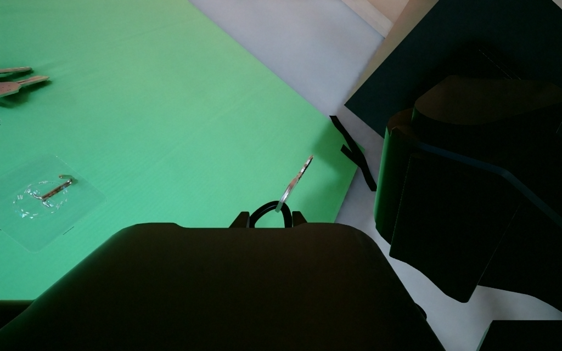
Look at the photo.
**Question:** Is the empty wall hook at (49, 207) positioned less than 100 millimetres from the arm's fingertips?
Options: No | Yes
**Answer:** No

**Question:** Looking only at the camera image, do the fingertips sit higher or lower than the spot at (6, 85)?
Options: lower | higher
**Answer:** lower

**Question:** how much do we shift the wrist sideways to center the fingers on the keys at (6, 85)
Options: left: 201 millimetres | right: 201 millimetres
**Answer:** left: 201 millimetres

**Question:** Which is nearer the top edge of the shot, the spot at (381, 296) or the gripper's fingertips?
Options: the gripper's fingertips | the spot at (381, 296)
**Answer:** the gripper's fingertips

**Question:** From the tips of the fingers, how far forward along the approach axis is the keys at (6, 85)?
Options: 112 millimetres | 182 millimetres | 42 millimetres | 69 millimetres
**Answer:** 112 millimetres

